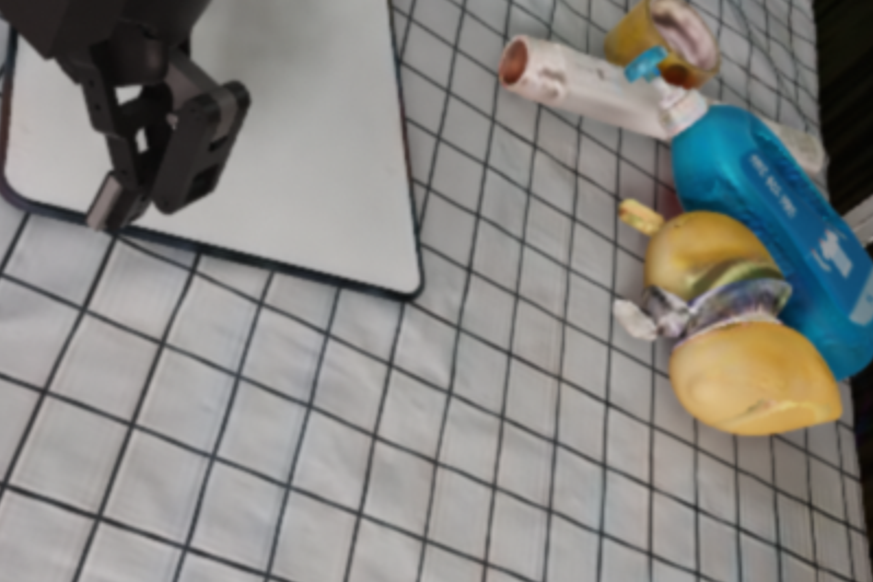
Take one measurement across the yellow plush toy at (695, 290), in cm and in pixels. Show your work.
True size ≈ 19.8 cm
Endpoints: (625, 199), (800, 426)
Apparent size = √((800 − 625)² + (426 − 199)²) = 287 px
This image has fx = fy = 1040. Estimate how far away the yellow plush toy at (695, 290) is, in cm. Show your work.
Depth = focal length × true size / apparent size = 1040 × 19.8 / 287 = 71.7 cm
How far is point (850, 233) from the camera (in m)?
0.84
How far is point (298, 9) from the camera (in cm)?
64.9
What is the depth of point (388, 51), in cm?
68.4
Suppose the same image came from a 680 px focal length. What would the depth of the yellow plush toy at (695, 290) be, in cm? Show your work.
Depth = focal length × true size / apparent size = 680 × 19.8 / 287 = 46.9 cm
